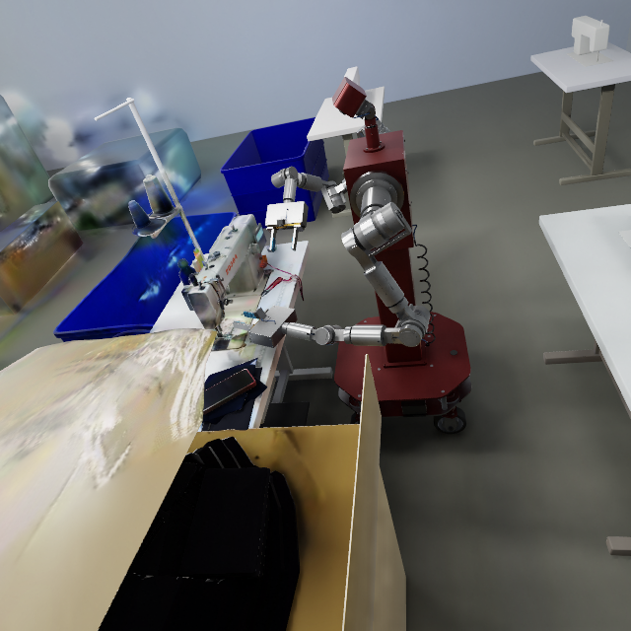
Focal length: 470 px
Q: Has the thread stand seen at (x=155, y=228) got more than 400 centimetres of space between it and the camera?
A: no
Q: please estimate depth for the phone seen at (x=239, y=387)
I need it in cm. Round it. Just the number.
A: 132
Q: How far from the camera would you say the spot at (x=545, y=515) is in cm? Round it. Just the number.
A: 160
